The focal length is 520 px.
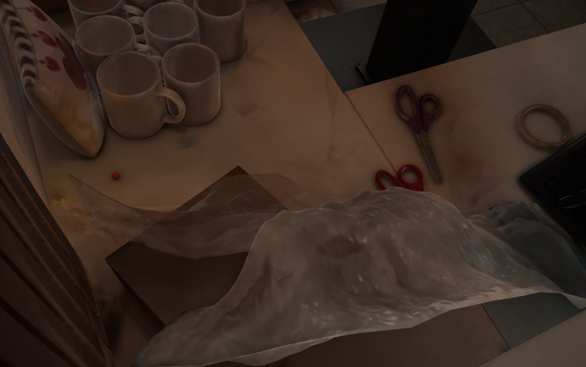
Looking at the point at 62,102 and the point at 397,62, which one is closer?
the point at 62,102

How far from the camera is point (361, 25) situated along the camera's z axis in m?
1.47

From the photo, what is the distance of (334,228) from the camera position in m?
0.53

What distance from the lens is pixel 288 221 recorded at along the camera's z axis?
1.668ft

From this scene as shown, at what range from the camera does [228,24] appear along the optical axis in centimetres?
78.8

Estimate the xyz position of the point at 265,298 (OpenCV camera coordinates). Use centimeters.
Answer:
(-2.5, 10.5, 47.3)

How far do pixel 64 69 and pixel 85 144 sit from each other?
106 mm

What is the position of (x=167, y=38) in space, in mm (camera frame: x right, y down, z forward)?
(-181, -207, 741)

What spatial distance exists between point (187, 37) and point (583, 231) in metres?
0.64

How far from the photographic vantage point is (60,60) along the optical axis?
647 millimetres

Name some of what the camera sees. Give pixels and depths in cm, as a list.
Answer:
- red scissors (417, 186): 75.8 cm
- purple scissors (420, 120): 82.3 cm
- white mug (127, 97): 67.9 cm
- heart print white pillow (36, 38): 63.8 cm

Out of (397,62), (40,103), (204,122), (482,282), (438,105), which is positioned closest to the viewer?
(482,282)

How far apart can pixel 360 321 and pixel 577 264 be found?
40.4cm

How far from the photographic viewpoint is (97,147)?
72.3 cm

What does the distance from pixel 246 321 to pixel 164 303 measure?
0.378ft

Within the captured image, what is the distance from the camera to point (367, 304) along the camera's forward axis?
491 millimetres

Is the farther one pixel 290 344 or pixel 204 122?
pixel 204 122

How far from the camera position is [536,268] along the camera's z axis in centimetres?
67.6
